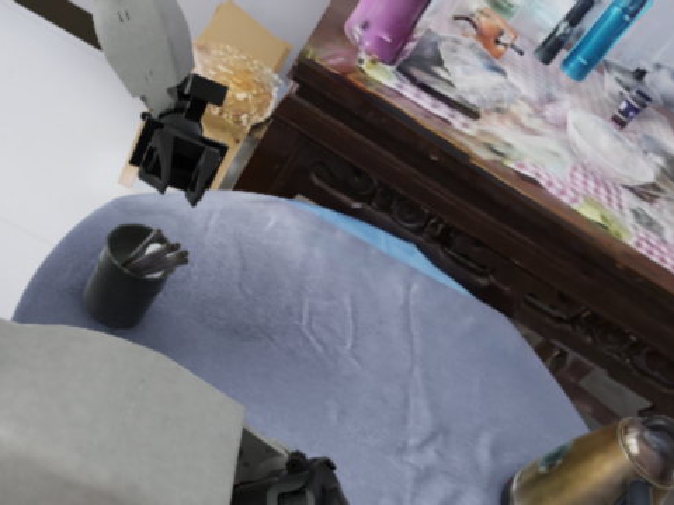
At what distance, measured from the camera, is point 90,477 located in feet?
1.006

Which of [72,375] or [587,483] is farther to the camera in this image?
[587,483]

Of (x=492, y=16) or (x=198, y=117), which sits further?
(x=492, y=16)

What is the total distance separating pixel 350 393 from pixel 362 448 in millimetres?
81

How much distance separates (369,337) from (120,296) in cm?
39.7

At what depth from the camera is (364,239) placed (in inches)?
48.68

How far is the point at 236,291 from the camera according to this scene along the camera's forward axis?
1009mm

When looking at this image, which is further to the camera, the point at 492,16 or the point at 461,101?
the point at 492,16

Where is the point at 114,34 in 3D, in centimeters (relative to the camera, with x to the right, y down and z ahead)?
(-27.1, -26.6, 90.2)

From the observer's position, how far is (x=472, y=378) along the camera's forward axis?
1.144m

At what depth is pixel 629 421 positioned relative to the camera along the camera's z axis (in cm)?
90.5

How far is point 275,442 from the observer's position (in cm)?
41.3

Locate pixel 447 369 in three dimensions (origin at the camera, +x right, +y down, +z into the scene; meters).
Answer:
(0.167, 0.178, 1.126)

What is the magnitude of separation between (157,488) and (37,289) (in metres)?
0.591

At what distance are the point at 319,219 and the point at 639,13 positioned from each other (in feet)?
3.303

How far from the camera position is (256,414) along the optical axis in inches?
34.75

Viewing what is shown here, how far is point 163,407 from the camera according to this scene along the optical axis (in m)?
0.355

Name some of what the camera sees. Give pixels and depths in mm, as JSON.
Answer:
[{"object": "blue flask", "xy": [589, 44], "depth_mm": 1767}, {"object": "crumpled plastic bag", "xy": [487, 76], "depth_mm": 1391}]
